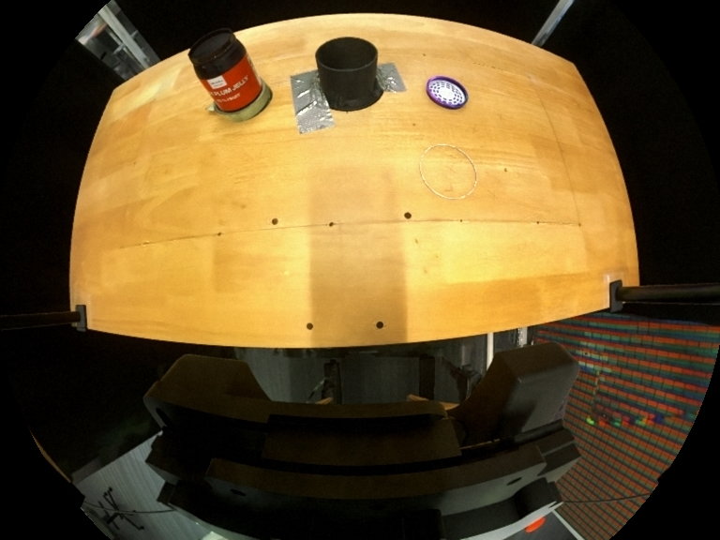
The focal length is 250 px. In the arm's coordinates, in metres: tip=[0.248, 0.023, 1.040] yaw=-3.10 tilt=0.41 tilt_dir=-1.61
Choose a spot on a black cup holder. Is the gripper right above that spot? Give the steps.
Black cup holder: pixel (346, 78)
Where the gripper would land: (358, 300)
Gap right in the image ~ -0.010 m
Gap up in the image ~ 0.324 m
Image right, in the arm's axes = (cos(yaw), sin(yaw)) = (cos(-3.10), sin(-3.10)) = (-0.999, -0.042)
Image up, in the arm's axes = (-sin(yaw), cos(yaw)) = (0.042, -0.999)
Move = gap right * image right + gap up * image up = -0.010 * (-0.999, -0.042) + 0.324 * (0.042, -0.999) = (0.024, -0.323) m
New position = tip + move = (0.248, 0.023) + (0.024, -0.323) = (0.272, -0.300) m
Distance to move = sqrt(0.024**2 + (-0.323)**2) = 0.324 m
Lined up (within 0.02 m)? 0.324 >= 0.02, so no
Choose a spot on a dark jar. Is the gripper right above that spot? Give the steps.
Dark jar: pixel (225, 70)
Where the gripper would land: (358, 300)
Gap right in the image ~ -0.151 m
Gap up in the image ~ 0.324 m
Image right, in the arm's axes = (cos(yaw), sin(yaw)) = (cos(-3.10), sin(-3.10)) = (-0.999, -0.042)
Image up, in the arm's axes = (-sin(yaw), cos(yaw)) = (0.042, -0.999)
Move = gap right * image right + gap up * image up = -0.151 * (-0.999, -0.042) + 0.324 * (0.042, -0.999) = (0.164, -0.317) m
New position = tip + move = (0.248, 0.023) + (0.164, -0.317) = (0.412, -0.294) m
Distance to move = sqrt(0.164**2 + (-0.317)**2) = 0.357 m
Lined up (within 0.02 m)? 0.357 >= 0.02, so no
